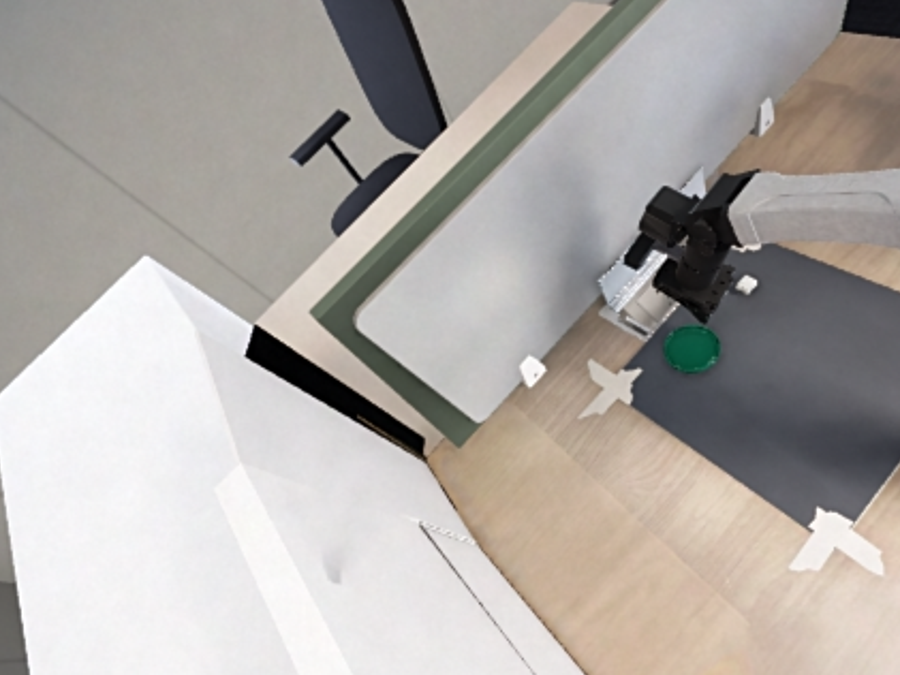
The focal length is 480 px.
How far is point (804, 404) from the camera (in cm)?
73.4
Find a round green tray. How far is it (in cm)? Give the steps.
Position in the image: (680, 344)
Edges: (667, 361), (715, 337)
Size in the image = √((715 - 667)² + (361 - 337)²) = 54 px
Real size ≈ 9.2 cm
Distance from the camera = focal length · real size / size in the image = 480 · 9.2 / 54 = 81.8 cm
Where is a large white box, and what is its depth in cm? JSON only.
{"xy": [323, 524], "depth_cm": 42.8}
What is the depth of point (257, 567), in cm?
34.9
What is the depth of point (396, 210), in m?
1.313
